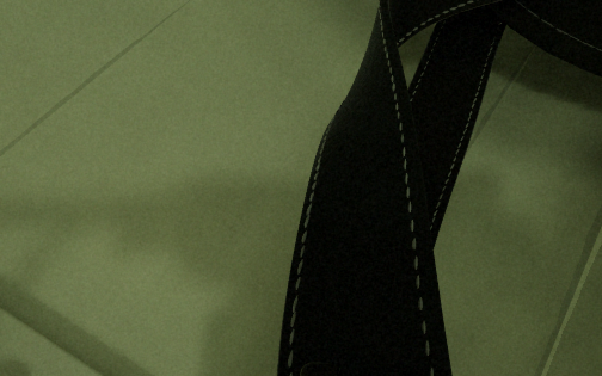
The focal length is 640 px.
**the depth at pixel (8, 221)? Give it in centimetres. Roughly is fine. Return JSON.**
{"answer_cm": 29}

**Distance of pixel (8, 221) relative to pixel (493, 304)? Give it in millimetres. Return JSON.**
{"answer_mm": 221}

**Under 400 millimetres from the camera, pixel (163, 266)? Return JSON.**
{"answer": true}

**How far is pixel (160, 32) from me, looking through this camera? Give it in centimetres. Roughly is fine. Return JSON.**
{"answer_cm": 36}

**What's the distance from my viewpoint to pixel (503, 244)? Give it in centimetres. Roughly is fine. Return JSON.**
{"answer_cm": 31}

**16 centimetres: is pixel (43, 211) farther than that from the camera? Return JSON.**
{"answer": true}

